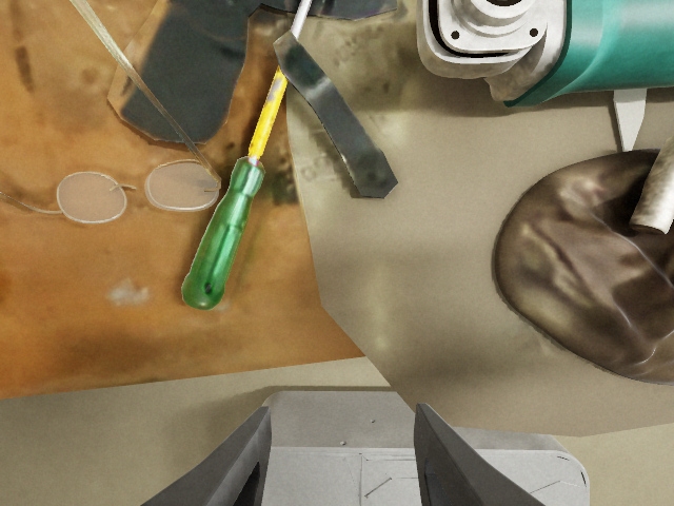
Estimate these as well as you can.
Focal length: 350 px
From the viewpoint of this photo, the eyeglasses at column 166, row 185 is 26.5 centimeters away.
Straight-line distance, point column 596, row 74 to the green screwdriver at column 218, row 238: 25.3 centimeters.
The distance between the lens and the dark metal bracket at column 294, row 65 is 24.0 centimeters.
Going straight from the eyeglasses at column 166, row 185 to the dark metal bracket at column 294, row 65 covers 12.7 centimeters.
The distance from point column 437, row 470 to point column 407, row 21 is 28.5 centimeters.
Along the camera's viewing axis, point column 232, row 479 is 7.4 centimeters out.
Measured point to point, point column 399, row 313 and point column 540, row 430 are 17.0 centimeters apart.
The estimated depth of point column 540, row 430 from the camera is 30.2 centimeters.
